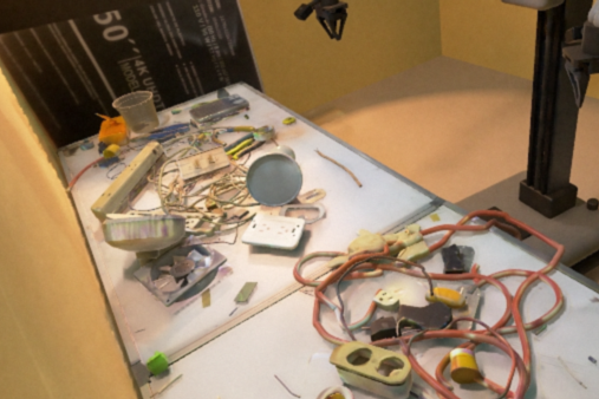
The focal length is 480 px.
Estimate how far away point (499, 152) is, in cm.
243.2
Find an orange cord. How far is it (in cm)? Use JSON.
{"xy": [512, 398], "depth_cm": 55.5}
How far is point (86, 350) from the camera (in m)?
0.531
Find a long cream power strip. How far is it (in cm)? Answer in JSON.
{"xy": [117, 200], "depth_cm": 102.9}
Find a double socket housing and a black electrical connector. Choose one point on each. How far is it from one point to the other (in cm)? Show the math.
Double socket housing: at (395, 387), depth ≈ 57.2 cm
Black electrical connector: at (460, 257), depth ≈ 77.4 cm
Gap in the image plane ≈ 17.8 cm
Depth gap = 77.4 - 57.2 = 20.2 cm
Distance = sqrt(gap in the image plane^2 + depth gap^2) = sqrt(17.8^2 + 20.2^2) = 26.9 cm
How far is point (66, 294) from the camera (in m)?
0.581
